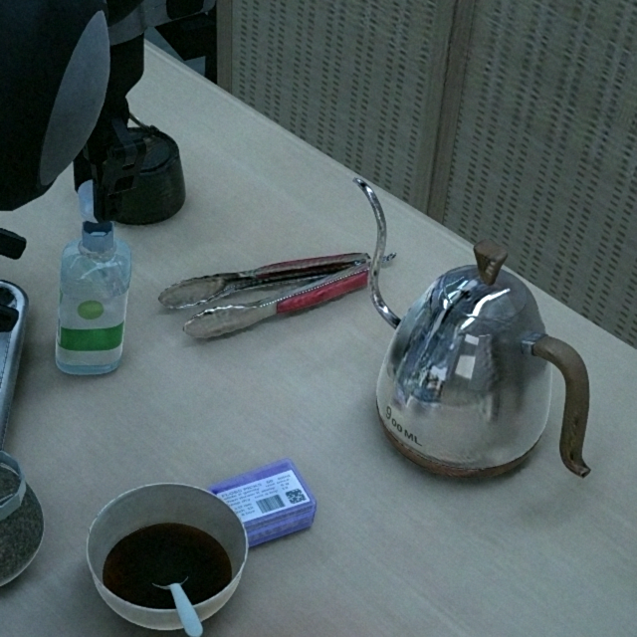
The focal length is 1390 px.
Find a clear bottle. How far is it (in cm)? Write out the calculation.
Location: (90, 298)
Edges: (58, 295), (127, 299)
Size in pixels = sqrt((127 - 58)^2 + (299 - 295)^2) = 69 px
Actual size: about 5.7 cm
Distance from the camera = focal length * actual size / size in pixels = 1390 * 5.7 / 69 = 114.8 cm
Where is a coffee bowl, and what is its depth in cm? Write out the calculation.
Location: (199, 531)
Edges: (93, 579), (245, 529)
Size in pixels = sqrt((245 - 93)^2 + (579 - 529)^2) = 160 px
Actual size: about 11.8 cm
Distance from the camera = focal length * actual size / size in pixels = 1390 * 11.8 / 160 = 102.5 cm
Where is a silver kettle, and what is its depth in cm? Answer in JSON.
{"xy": [466, 424], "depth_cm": 110.9}
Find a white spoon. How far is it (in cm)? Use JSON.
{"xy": [186, 614], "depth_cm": 95.5}
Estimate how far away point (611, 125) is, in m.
1.851
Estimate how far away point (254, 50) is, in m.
2.363
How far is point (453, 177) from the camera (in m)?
2.141
